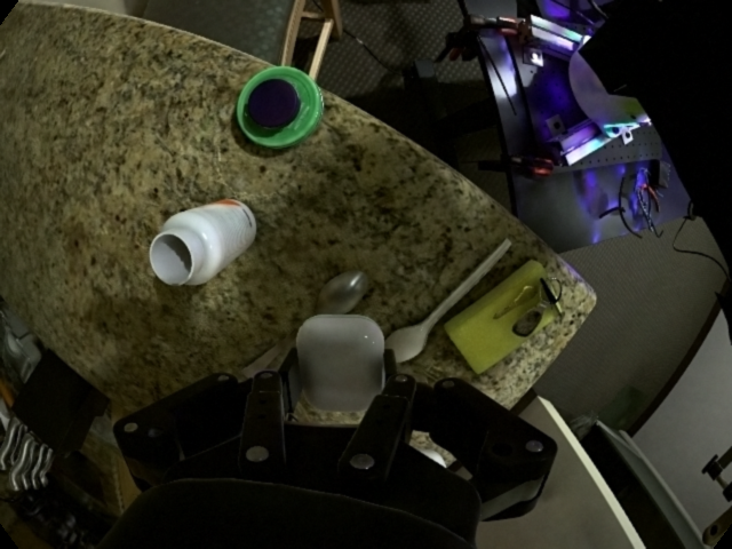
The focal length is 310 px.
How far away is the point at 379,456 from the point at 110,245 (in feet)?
1.146

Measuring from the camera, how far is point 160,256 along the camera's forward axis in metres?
0.167

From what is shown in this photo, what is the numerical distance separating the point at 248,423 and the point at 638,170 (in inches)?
31.44

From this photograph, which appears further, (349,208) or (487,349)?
(487,349)

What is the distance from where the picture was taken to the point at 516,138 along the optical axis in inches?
17.58

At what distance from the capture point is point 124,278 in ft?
0.871

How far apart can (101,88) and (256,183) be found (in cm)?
23.0

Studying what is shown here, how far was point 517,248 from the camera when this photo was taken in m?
0.272

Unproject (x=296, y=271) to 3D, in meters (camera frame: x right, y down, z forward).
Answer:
(-0.063, -0.003, 0.271)

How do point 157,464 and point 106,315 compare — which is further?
point 106,315

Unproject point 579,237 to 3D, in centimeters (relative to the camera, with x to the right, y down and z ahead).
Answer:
(43.1, -7.5, 50.9)

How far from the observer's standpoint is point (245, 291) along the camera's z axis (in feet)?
0.904

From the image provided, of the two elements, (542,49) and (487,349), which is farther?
(542,49)

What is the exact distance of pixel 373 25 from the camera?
95.1 cm

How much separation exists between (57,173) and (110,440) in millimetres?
681

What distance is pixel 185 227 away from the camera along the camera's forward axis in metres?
0.165

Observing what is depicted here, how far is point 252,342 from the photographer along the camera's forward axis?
11.60 inches
